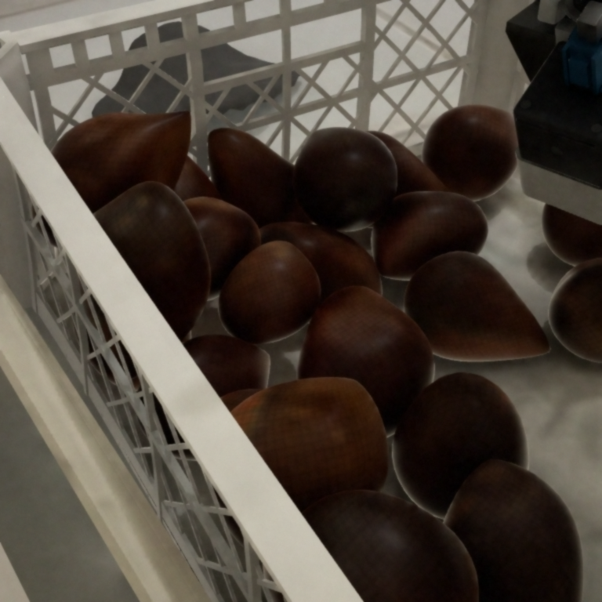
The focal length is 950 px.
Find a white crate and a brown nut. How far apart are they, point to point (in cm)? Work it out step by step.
White crate: at (200, 531), depth ≈ 36.4 cm
Brown nut: at (448, 295), depth ≈ 40.6 cm
Offset in the image plane ≈ 13.6 cm
Depth offset = 40.6 - 36.4 = 4.2 cm
Distance = sqrt(offset in the image plane^2 + depth offset^2) = sqrt(13.6^2 + 4.2^2) = 14.2 cm
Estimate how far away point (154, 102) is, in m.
0.575
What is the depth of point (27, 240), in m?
0.427
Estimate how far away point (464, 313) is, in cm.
40.4
